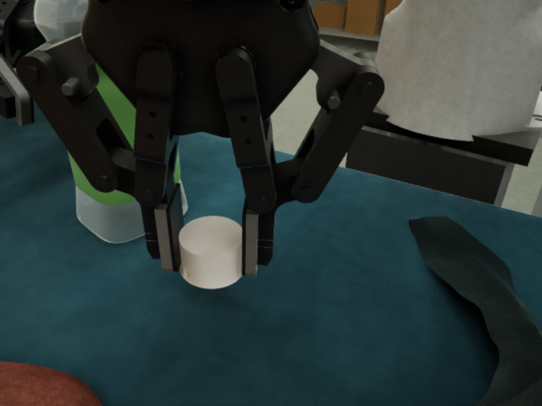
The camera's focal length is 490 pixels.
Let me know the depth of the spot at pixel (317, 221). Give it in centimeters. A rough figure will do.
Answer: 32 cm
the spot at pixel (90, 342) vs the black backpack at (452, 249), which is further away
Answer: the black backpack at (452, 249)
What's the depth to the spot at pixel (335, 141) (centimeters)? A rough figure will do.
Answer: 18 cm
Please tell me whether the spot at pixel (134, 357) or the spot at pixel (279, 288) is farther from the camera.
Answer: the spot at pixel (279, 288)
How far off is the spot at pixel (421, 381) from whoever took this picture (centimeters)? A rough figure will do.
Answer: 21 cm
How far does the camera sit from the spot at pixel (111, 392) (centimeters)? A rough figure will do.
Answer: 20 cm
